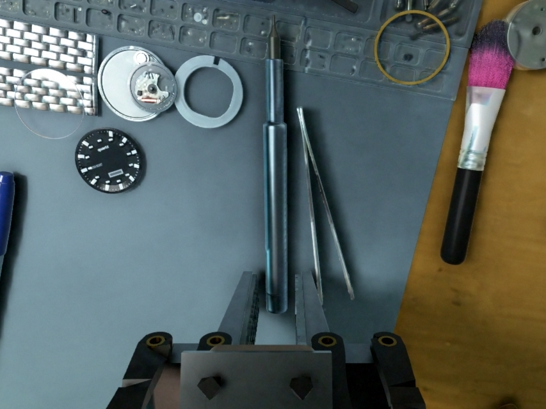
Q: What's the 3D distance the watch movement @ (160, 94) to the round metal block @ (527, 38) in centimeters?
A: About 16 cm, straight-line.
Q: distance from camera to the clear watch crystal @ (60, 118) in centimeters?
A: The depth is 20 cm.
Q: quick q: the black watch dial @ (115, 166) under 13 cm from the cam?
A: no
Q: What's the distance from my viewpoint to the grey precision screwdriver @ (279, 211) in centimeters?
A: Maybe 20 cm.
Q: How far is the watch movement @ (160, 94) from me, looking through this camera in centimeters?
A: Around 19 cm.
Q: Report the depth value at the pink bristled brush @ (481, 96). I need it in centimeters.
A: Roughly 19 cm from the viewpoint.
